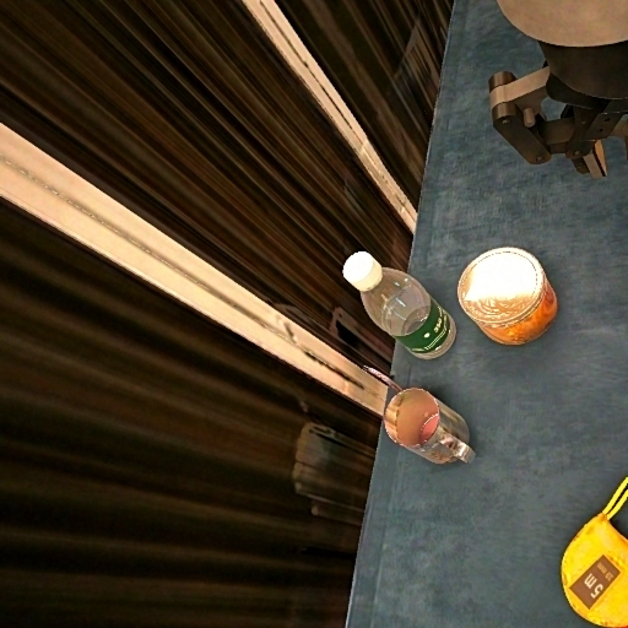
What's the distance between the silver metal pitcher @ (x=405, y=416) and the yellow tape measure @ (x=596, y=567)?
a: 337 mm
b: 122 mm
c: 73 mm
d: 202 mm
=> d
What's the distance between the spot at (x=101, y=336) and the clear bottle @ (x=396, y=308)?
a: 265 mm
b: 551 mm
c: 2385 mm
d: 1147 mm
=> a
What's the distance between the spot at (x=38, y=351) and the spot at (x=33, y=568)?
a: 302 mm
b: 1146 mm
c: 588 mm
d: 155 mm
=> d
